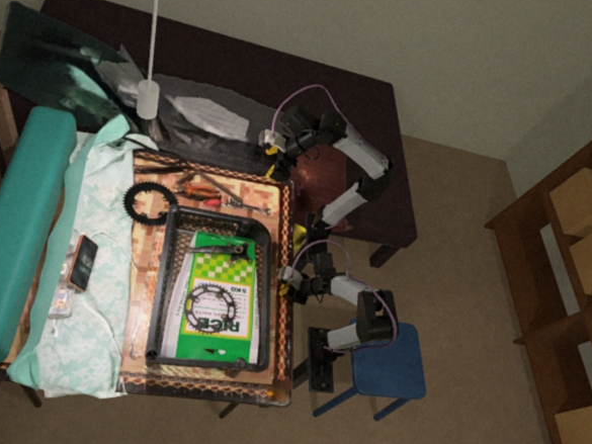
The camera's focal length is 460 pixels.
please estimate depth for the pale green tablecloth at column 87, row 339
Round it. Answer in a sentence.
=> From where the picture was taken, the pale green tablecloth at column 87, row 339 is about 1.3 meters away.
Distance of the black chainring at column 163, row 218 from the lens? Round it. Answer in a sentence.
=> The depth of the black chainring at column 163, row 218 is 1.6 meters.
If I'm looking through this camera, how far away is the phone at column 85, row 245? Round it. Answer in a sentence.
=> Looking through the camera, the phone at column 85, row 245 is about 1.4 meters away.
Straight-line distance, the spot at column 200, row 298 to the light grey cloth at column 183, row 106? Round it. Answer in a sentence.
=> A straight line from the spot at column 200, row 298 to the light grey cloth at column 183, row 106 would be 0.9 meters long.
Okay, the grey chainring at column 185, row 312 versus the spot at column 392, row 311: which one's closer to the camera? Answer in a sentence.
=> When the grey chainring at column 185, row 312 and the spot at column 392, row 311 are compared by distance to the camera, the closer is the spot at column 392, row 311.
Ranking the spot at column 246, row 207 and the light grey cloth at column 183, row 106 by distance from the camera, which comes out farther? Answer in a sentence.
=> Measured from the camera, the farther of the spot at column 246, row 207 and the light grey cloth at column 183, row 106 is the light grey cloth at column 183, row 106.
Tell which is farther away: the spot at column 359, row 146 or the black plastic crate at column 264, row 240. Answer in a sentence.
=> Between the black plastic crate at column 264, row 240 and the spot at column 359, row 146, the one that lies farther from the camera is the black plastic crate at column 264, row 240.
